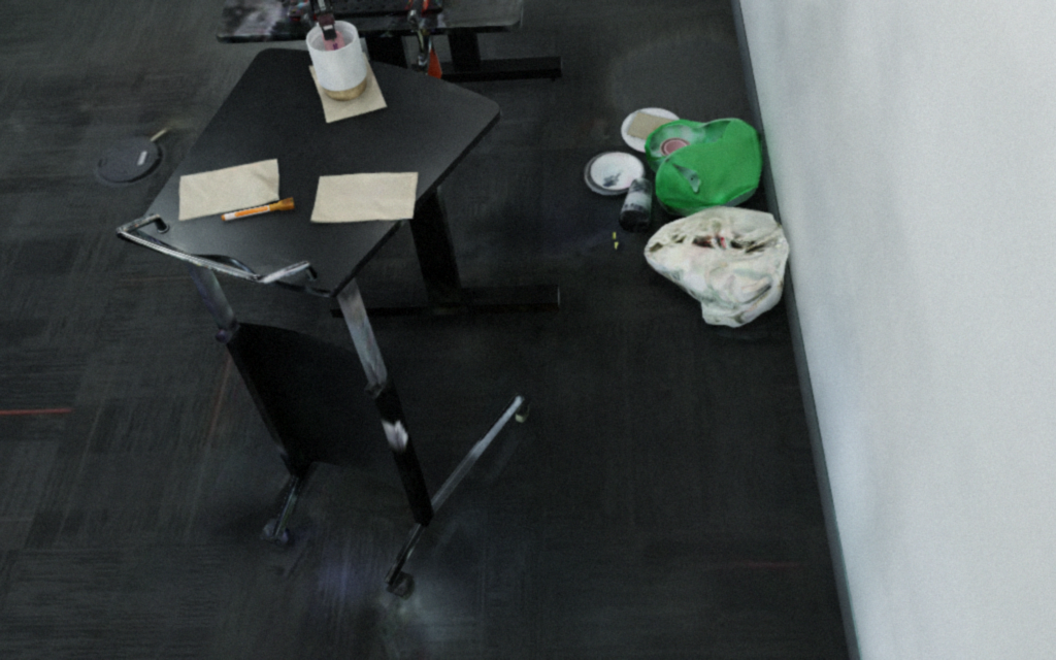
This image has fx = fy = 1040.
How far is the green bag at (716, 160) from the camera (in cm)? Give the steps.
Physical size ≈ 31.6 cm
Edge pixels: (655, 173), (761, 151)
Apparent size = √((761 - 655)² + (173 - 151)²) = 108 px
Depth = focal length × physical size / apparent size = 1040 × 31.6 / 108 = 304.3 cm
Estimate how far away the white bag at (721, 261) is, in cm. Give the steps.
Physical size ≈ 30.0 cm
Edge pixels: (689, 294), (770, 213)
Apparent size = √((770 - 689)² + (294 - 213)²) = 115 px
Depth = focal length × physical size / apparent size = 1040 × 30.0 / 115 = 271.3 cm
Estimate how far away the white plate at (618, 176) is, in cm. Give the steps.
Physical size ≈ 15.7 cm
Edge pixels: (589, 171), (643, 171)
Apparent size = 643 - 589 = 54 px
Depth = focal length × physical size / apparent size = 1040 × 15.7 / 54 = 302.4 cm
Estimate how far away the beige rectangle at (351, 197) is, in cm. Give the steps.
Physical size ≈ 16.5 cm
Edge pixels: (315, 198), (415, 196)
Apparent size = √((415 - 315)² + (198 - 196)²) = 100 px
Depth = focal length × physical size / apparent size = 1040 × 16.5 / 100 = 171.6 cm
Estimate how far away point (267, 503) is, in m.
2.49
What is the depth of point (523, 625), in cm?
224.2
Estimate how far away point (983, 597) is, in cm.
132.8
